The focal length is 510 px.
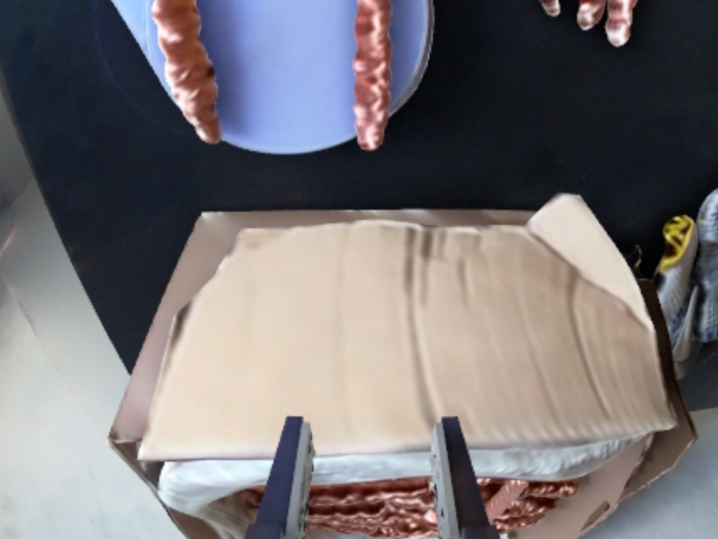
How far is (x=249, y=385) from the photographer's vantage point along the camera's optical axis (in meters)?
0.198

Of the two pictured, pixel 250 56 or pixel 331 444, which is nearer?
pixel 331 444

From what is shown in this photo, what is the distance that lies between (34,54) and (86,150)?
75 millimetres

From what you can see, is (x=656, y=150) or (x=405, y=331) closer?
(x=405, y=331)

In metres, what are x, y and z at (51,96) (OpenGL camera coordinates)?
(-0.197, 0.110, -0.272)

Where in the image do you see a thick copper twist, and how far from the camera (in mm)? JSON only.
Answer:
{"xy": [197, 89], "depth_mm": 215}

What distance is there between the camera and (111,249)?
35.9 centimetres

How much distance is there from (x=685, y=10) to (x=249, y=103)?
0.255 metres

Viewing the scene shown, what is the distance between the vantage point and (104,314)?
0.411m

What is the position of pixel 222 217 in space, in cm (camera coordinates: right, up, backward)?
(-9.1, 3.5, -33.1)

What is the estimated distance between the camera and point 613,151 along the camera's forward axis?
298 millimetres

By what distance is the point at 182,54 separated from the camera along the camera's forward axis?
20.3 centimetres

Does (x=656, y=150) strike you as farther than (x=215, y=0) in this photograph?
Yes

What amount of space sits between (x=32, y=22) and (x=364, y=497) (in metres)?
0.345

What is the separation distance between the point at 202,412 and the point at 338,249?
102 millimetres

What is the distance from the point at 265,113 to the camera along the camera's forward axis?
0.244 metres

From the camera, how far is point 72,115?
0.282m

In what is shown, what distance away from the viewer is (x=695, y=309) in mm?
338
